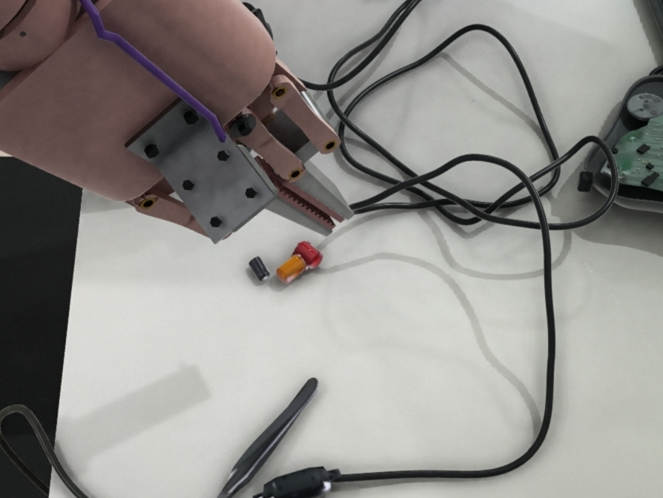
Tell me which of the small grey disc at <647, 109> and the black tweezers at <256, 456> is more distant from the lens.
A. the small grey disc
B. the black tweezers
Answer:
A
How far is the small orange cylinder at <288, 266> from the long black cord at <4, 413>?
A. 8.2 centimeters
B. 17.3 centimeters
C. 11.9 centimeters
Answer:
B
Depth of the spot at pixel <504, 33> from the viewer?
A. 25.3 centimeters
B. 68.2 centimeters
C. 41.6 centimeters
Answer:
B
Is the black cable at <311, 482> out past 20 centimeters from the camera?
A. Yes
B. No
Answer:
A
